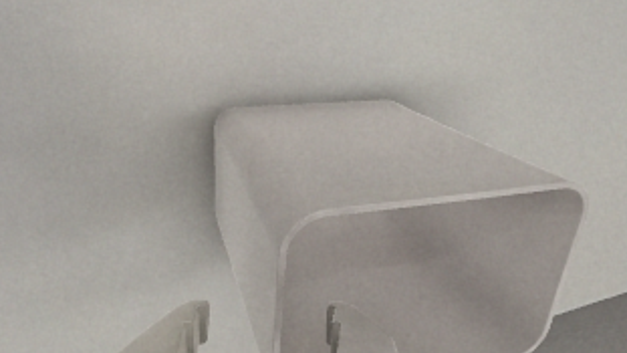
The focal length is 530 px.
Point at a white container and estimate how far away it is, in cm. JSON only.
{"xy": [337, 220], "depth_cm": 24.2}
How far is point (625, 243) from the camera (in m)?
0.324
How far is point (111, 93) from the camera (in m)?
0.200
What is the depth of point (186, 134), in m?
0.215
